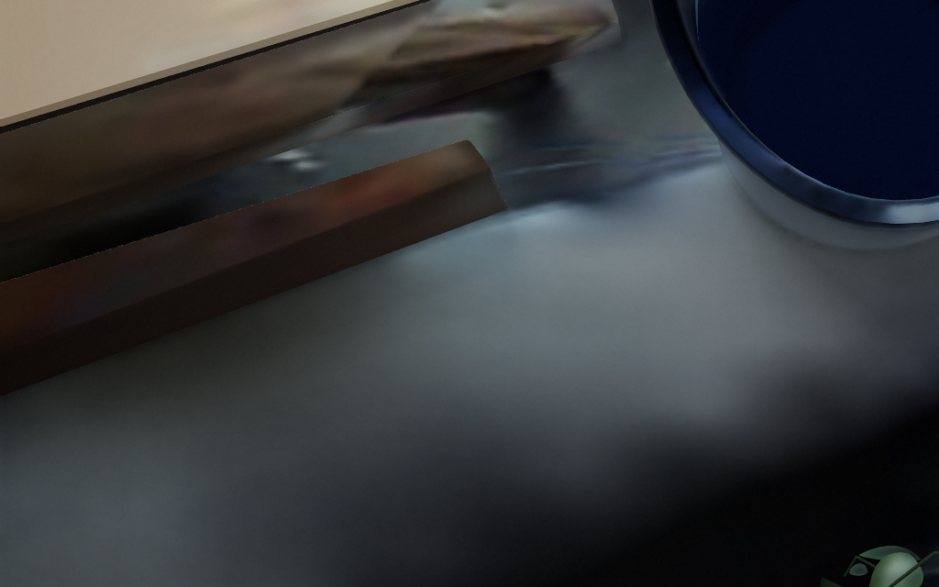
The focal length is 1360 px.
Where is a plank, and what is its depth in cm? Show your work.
Pixel: (424, 67)
Opposite edges: (281, 46), (312, 142)
Span in the image = √((312 − 281)² + (142 − 46)²) = 101 px
Physical span ≈ 10.0 cm
Distance = focal length × physical span / span in the image = 1360 × 10.0 / 101 = 134.7 cm
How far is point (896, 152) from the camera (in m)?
1.248
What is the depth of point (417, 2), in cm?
138.4
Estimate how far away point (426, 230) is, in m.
1.310
